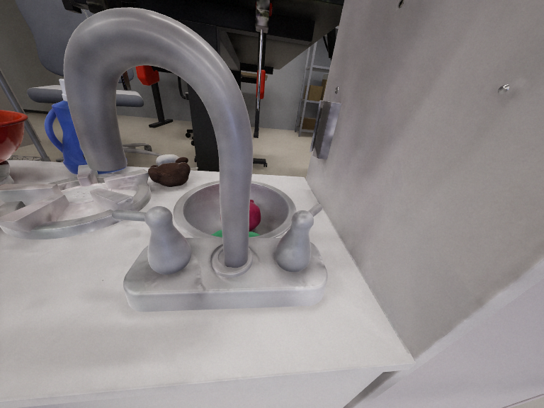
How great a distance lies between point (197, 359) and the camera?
0.109m

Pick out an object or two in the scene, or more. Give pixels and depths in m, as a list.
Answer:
- grey tap [87,93]: 0.089 m
- tap knob [285,251]: 0.141 m

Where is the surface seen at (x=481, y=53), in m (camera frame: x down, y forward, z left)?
(-0.076, 0.091, -0.105)

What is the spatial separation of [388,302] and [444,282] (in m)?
0.051

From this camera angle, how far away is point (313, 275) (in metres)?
0.146

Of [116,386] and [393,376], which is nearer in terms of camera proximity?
[116,386]

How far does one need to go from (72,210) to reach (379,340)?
311 millimetres

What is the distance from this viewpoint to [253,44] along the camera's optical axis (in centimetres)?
70.4

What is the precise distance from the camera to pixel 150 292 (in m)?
0.122

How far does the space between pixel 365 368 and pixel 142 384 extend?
12.9 centimetres

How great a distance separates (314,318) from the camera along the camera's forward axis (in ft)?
0.446

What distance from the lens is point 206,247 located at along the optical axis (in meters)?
0.161

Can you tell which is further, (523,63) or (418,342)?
(418,342)

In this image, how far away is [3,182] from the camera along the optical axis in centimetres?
22.8

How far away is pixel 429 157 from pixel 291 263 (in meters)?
0.117

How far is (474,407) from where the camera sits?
0.236 m

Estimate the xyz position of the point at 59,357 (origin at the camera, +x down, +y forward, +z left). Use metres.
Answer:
(0.087, 0.103, 0.121)

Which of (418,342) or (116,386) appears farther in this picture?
(418,342)
